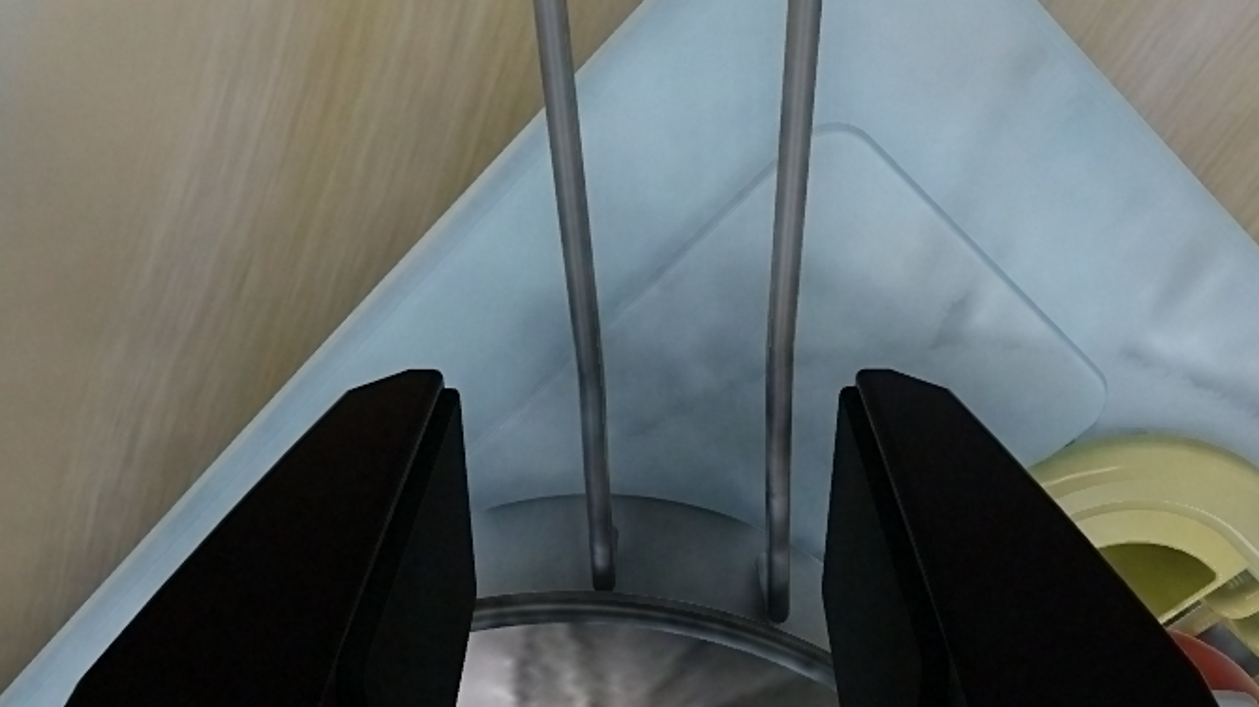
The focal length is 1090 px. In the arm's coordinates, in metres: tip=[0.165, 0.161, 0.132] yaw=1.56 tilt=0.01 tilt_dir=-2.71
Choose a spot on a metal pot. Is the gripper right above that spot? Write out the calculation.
Metal pot: pixel (637, 587)
Where the gripper would land: (635, 315)
Error right in the picture ≈ 0.000 m
Error up in the picture ≈ -0.021 m
Picture right, in the arm's axes = (cos(yaw), sin(yaw)) = (cos(1.56), sin(1.56)) = (0.011, 1.000)
Picture up, in the arm's axes = (-sin(yaw), cos(yaw)) = (-1.000, 0.011)
Move = error right * picture right + error up * picture up = 0.000 * (0.011, 1.000) + (-0.021) * (-1.000, 0.011) = (0.021, 0.000) m
Goal = tip + move = (0.165, 0.161) + (0.021, 0.000) = (0.186, 0.161) m
Length of the move = sqrt(0.021^2 + 0.000^2) = 0.021 m
Lined up (within 0.02 m)? 0.021 >= 0.02, so no
